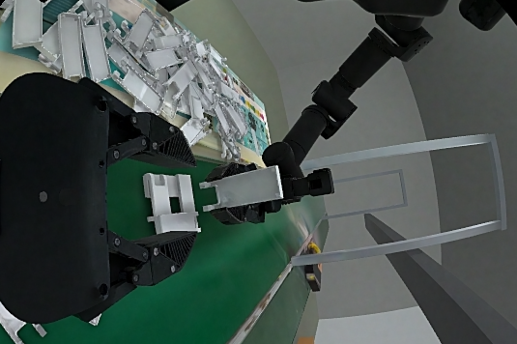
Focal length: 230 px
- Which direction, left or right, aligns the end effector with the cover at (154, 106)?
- Left.
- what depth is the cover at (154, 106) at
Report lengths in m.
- ~0.317 metres.
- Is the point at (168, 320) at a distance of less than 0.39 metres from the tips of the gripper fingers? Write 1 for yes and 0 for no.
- 1
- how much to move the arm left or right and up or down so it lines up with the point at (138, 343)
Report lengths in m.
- Left: 0.118 metres; down: 0.195 metres.
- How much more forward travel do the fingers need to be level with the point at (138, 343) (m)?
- ~0.040 metres.
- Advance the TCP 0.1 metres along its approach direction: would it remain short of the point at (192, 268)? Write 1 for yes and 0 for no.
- 1
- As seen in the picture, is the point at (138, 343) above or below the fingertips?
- Below.
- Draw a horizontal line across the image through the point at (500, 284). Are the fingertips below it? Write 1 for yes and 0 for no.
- 0.
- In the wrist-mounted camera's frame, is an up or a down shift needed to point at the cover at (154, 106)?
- Up.
